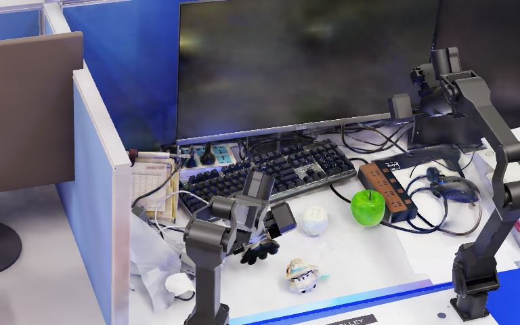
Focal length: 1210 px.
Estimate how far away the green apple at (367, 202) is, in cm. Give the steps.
Actual size ≈ 8.6 cm
Edges: (367, 189), (367, 226)
Size in pixels = 226 - 189 = 37 px
Depth = focal length · actual size / size in pixels = 1210 · 8.6 / 37 = 281.2 cm
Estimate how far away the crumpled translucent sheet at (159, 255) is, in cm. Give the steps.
Actual size ≈ 8.7 cm
Edges: (137, 266), (172, 249)
Size in pixels = √((172 - 137)² + (266 - 249)²) = 39 px
Depth = focal length · actual size / size in pixels = 1210 · 8.7 / 39 = 269.9 cm
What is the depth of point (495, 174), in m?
2.344
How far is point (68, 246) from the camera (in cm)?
268.0
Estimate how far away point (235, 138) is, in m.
2.877
